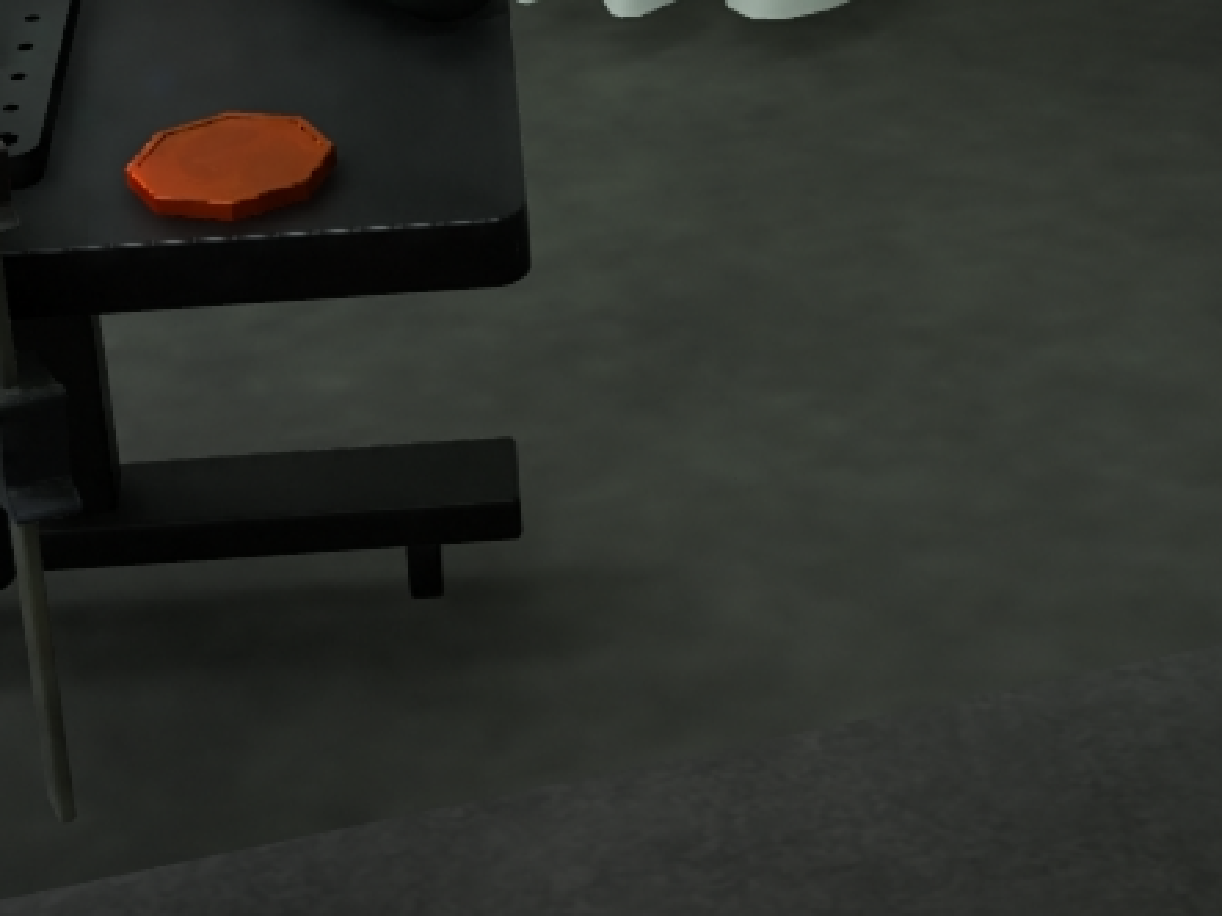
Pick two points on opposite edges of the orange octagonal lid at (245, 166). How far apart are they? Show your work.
Actual span ≈ 6.7 cm
Edges: (127, 166), (333, 166)
Span in the image = 333 - 127 = 206 px
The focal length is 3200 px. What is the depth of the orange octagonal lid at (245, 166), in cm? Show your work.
Depth = focal length · actual span / span in the image = 3200 · 6.7 / 206 = 104.1 cm
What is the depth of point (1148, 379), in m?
2.497
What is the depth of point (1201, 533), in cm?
230.1
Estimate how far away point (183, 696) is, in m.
2.194
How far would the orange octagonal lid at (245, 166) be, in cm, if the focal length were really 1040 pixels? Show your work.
Depth = focal length · actual span / span in the image = 1040 · 6.7 / 206 = 33.8 cm
